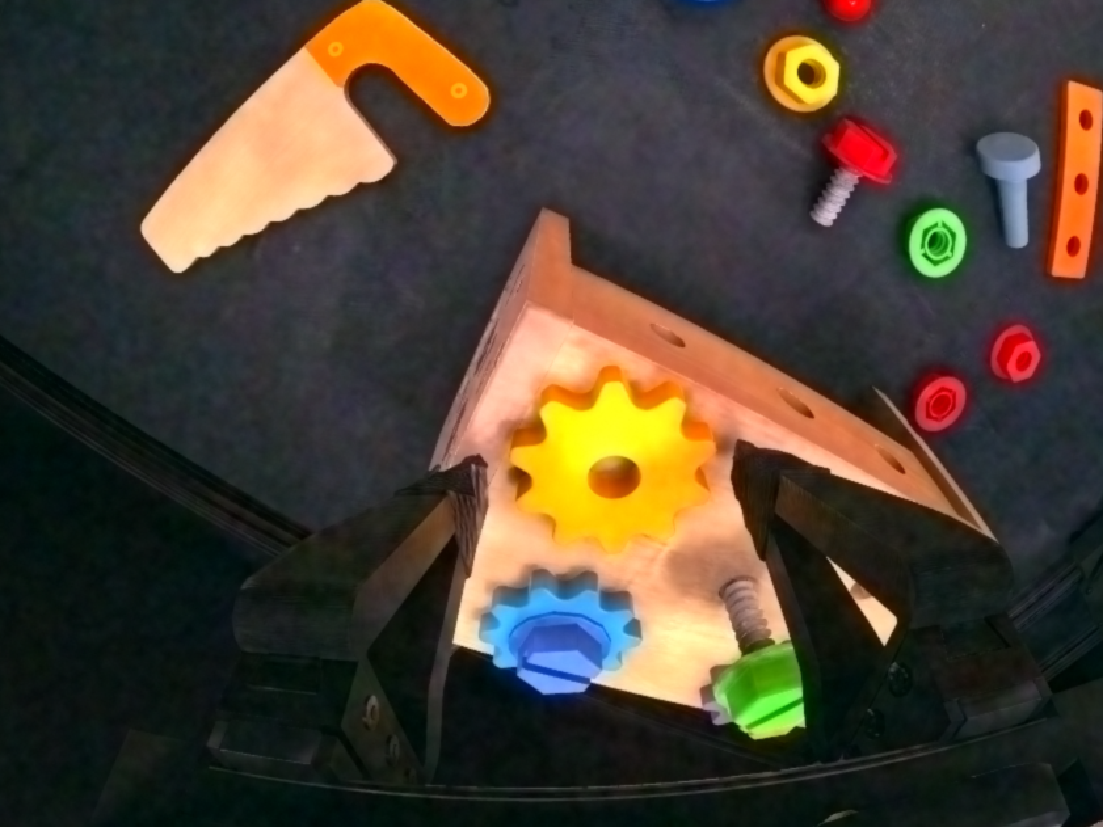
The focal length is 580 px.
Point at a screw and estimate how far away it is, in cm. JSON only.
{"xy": [552, 658], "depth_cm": 17.3}
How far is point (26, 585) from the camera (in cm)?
21.6
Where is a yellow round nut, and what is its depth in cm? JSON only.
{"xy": [800, 53], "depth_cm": 17.2}
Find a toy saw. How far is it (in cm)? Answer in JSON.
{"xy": [255, 163], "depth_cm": 20.8}
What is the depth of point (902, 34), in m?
0.17
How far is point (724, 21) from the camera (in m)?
0.18
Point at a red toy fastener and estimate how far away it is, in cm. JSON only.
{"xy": [1017, 344], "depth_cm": 24.1}
